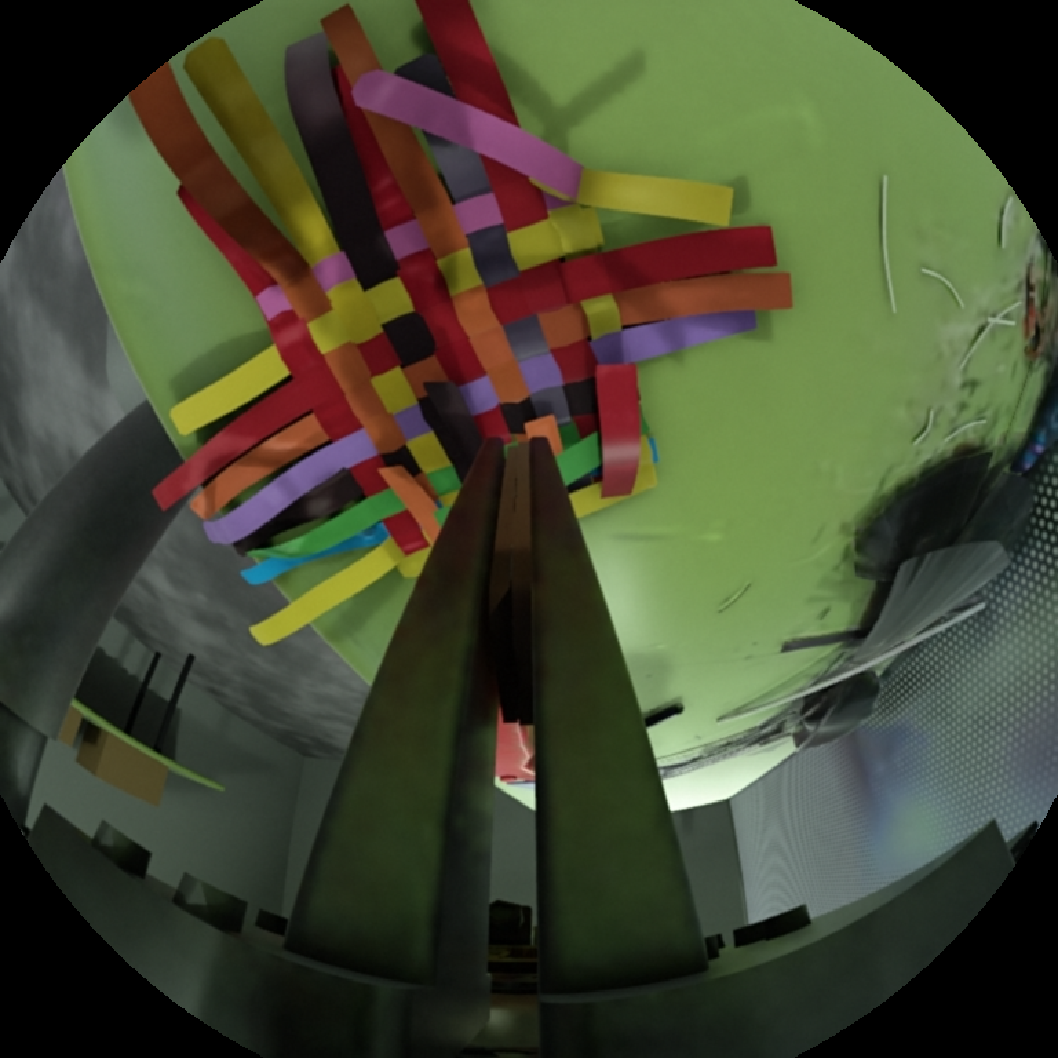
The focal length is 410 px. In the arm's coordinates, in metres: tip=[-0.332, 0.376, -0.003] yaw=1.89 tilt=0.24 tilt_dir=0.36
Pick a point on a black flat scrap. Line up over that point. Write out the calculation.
Black flat scrap: pixel (896, 526)
Going straight down, the gripper lands at: (518, 372)
Error right in the picture ≈ 0.245 m
Error up in the picture ≈ -0.080 m
Picture right, in the arm's axes = (cos(yaw), sin(yaw)) = (cos(1.89), sin(1.89)) = (-0.314, 0.949)
Picture up, in the arm's axes = (-sin(yaw), cos(yaw)) = (-0.949, -0.314)
Move = error right × picture right + error up × picture up = 0.245 × (-0.314, 0.949) + (-0.080) × (-0.949, -0.314) = (-0.001, 0.258) m
New position = tip + move = (-0.332, 0.376) + (-0.001, 0.258) = (-0.333, 0.634) m
Length of the move = √((-0.001)² + 0.258²) = 0.258 m
Lined up before moving (within 0.02 m)? 0.258 ≥ 0.02, so no
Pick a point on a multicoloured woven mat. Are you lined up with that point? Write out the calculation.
Multicoloured woven mat: pixel (606, 459)
Going straight down, the gripper lands at: (518, 372)
Error right in the picture ≈ 0.033 m
Error up in the picture ≈ -0.029 m
Picture right, in the arm's axes = (cos(yaw), sin(yaw)) = (cos(1.89), sin(1.89)) = (-0.314, 0.949)
Picture up, in the arm's axes = (-sin(yaw), cos(yaw)) = (-0.949, -0.314)
Move = error right × picture right + error up × picture up = 0.033 × (-0.314, 0.949) + (-0.029) × (-0.949, -0.314) = (0.017, 0.040) m
New position = tip + move = (-0.332, 0.376) + (0.017, 0.040) = (-0.315, 0.416) m
Length of the move = √(0.017² + 0.040²) = 0.043 m
Lined up (within 0.02 m)? 0.043 ≥ 0.02, so no
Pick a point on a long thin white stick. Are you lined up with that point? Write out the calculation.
Long thin white stick: pixel (940, 627)
Going straight down, the gripper lands at: (518, 372)
Error right in the picture ≈ 0.382 m
Error up in the picture ≈ -0.178 m
Picture right, in the arm's axes = (cos(yaw), sin(yaw)) = (cos(1.89), sin(1.89)) = (-0.314, 0.949)
Picture up, in the arm's axes = (-sin(yaw), cos(yaw)) = (-0.949, -0.314)
Move = error right × picture right + error up × picture up = 0.382 × (-0.314, 0.949) + (-0.178) × (-0.949, -0.314) = (0.049, 0.418) m
New position = tip + move = (-0.332, 0.376) + (0.049, 0.418) = (-0.283, 0.794) m
Length of the move = √(0.049² + 0.418²) = 0.421 m
Lined up (within 0.02 m)? 0.421 ≥ 0.02, so no
